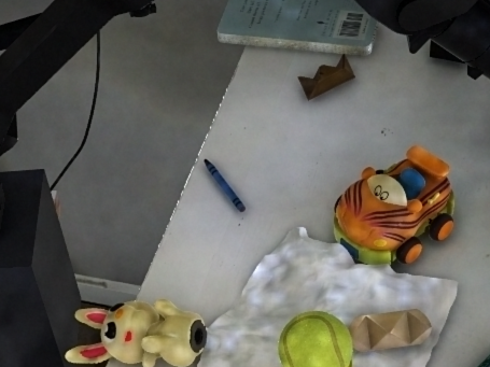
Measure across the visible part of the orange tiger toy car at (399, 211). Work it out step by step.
Physical span ≈ 9.0 cm
Edges: (367, 167), (422, 243)
Span in the image = √((422 - 367)² + (243 - 167)²) = 94 px
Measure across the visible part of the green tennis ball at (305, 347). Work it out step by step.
Physical span ≈ 6.2 cm
Edges: (277, 347), (352, 347)
Span in the image = 352 - 277 = 75 px
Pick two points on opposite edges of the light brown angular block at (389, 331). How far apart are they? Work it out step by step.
Physical span ≈ 3.2 cm
Edges: (387, 312), (392, 347)
Span in the image = √((392 - 387)² + (347 - 312)²) = 35 px
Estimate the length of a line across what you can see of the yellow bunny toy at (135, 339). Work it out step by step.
Physical span ≈ 5.6 cm
Edges: (132, 301), (137, 362)
Span in the image = √((137 - 132)² + (362 - 301)²) = 61 px
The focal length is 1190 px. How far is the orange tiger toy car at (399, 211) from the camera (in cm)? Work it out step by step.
Distance = focal length · physical span / span in the image = 1190 · 9.0 / 94 = 113.9 cm
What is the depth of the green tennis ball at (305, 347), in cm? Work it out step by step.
Distance = focal length · physical span / span in the image = 1190 · 6.2 / 75 = 98.4 cm
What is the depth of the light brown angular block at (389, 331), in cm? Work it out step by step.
Distance = focal length · physical span / span in the image = 1190 · 3.2 / 35 = 108.8 cm
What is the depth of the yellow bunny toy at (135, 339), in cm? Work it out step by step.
Distance = focal length · physical span / span in the image = 1190 · 5.6 / 61 = 109.2 cm
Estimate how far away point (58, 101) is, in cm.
215.1
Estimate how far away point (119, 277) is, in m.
2.49
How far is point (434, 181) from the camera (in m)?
1.14
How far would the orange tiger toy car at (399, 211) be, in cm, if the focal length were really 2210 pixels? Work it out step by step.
Distance = focal length · physical span / span in the image = 2210 · 9.0 / 94 = 211.6 cm
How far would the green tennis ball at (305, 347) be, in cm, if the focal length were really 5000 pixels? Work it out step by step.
Distance = focal length · physical span / span in the image = 5000 · 6.2 / 75 = 413.3 cm
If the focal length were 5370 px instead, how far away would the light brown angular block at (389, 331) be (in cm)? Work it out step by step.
Distance = focal length · physical span / span in the image = 5370 · 3.2 / 35 = 491.0 cm
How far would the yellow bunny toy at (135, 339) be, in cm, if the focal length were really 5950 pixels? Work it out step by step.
Distance = focal length · physical span / span in the image = 5950 · 5.6 / 61 = 546.2 cm
